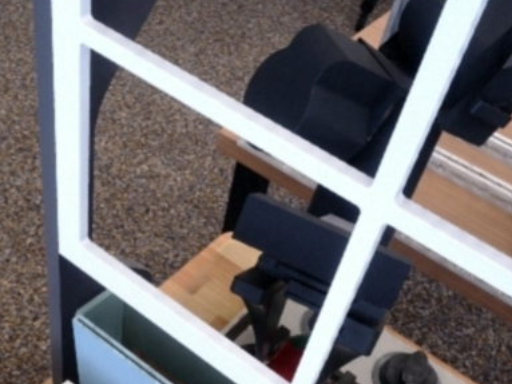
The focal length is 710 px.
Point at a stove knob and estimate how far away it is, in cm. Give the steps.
Location: (403, 383)
Edge pixels: (379, 377), (437, 377)
Size in the image = 437 - 379 = 58 px
Actual size ≈ 4.7 cm
Distance from the camera = focal length * actual size / size in the image = 710 * 4.7 / 58 = 57.5 cm
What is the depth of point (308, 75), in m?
0.364
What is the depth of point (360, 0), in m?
2.227
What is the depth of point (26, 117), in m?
1.610
